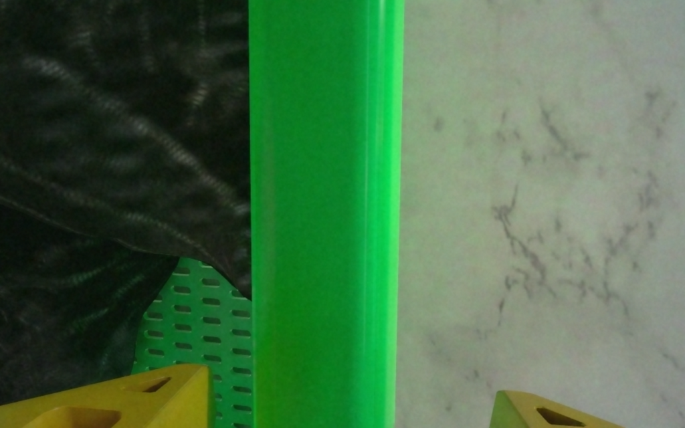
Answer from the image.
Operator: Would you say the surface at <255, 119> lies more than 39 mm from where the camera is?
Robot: yes
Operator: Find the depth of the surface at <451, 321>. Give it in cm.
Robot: approx. 18.2 cm
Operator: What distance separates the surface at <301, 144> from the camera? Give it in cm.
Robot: approx. 8.1 cm
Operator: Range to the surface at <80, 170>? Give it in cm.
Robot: approx. 12.4 cm
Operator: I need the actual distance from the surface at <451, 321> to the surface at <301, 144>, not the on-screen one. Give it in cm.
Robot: approx. 12.1 cm
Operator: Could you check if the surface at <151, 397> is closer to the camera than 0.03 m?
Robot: no
